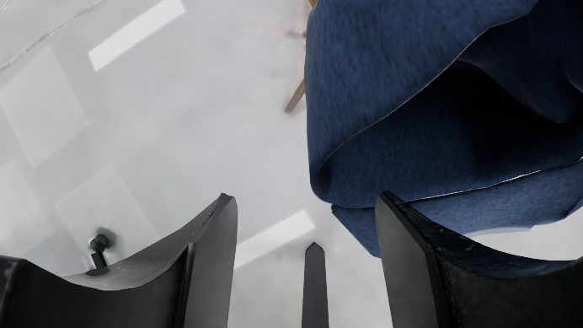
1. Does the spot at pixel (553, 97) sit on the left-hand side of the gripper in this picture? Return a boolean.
false
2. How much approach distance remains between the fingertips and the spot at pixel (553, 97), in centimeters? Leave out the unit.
4.6
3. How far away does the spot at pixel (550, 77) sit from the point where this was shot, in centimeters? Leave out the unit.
17.1
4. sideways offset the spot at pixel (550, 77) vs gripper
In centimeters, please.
12.7 right
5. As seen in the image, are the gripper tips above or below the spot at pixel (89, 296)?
above
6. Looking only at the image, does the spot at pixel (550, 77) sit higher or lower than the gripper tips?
higher
